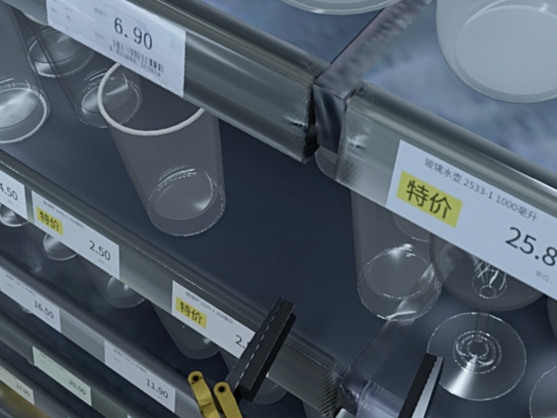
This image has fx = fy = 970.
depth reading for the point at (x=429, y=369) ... 603 mm
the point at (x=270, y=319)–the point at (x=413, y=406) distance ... 109 mm
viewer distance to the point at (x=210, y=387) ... 606 mm
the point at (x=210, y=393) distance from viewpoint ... 604 mm
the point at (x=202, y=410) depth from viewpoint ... 622 mm
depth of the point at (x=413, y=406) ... 589 mm
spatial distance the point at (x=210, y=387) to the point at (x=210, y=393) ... 4 mm
